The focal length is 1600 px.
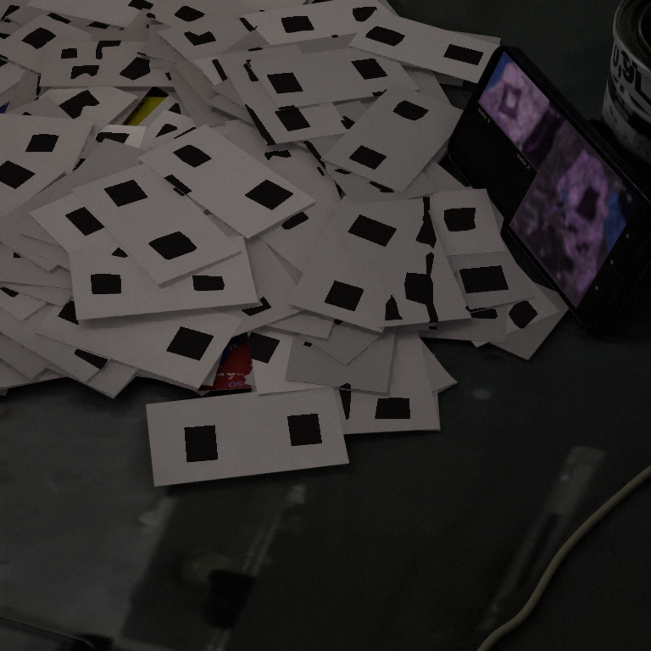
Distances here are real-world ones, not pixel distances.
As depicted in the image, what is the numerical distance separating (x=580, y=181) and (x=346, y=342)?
144 millimetres

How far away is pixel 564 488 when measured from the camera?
726mm

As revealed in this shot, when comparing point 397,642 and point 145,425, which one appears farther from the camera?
point 145,425

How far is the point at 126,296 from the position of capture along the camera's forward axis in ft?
2.590

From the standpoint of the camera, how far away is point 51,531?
71.0 centimetres

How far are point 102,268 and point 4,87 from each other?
188 millimetres

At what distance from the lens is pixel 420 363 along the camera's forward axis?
0.778 metres

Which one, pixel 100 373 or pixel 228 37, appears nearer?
pixel 100 373

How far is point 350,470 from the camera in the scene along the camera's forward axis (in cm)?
73.5

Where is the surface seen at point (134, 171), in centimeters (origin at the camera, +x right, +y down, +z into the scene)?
(-10.2, -8.2, 85.8)

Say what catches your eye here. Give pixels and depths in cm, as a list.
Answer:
- black phone (526,160): 83.9 cm
- card (405,256): 82.1 cm

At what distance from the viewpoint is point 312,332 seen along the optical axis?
2.567ft

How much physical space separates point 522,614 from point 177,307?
233 millimetres

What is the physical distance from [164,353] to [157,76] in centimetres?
22.8

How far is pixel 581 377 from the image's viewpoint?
777 mm

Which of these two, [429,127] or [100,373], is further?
[429,127]

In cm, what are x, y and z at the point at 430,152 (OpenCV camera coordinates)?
(5.8, -9.6, 88.5)

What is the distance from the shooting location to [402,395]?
0.763 meters
